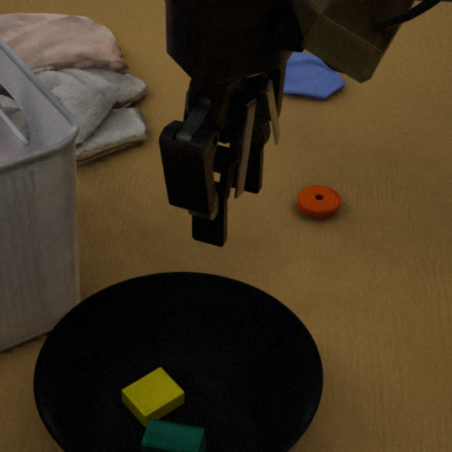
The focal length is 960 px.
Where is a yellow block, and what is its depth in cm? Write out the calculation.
Position in the image: (140, 401)
Edge pixels: (130, 410), (175, 382)
Size in the image = sqrt((175 - 130)^2 + (410 - 382)^2) = 53 px
Actual size: about 3.4 cm
Depth = focal length * actual size / size in the image = 960 * 3.4 / 53 = 61.6 cm
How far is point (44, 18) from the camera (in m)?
0.927
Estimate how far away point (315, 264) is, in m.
0.748
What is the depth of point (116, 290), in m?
0.627
